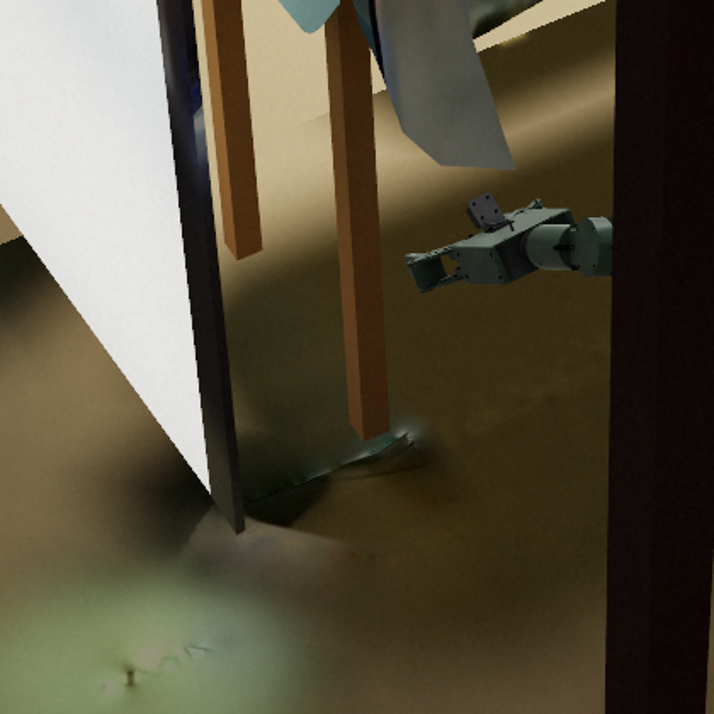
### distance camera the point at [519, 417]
around 14.4 ft

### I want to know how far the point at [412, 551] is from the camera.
around 14.0 ft

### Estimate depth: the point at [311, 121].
around 15.5 ft

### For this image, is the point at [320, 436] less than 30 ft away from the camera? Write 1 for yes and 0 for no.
1

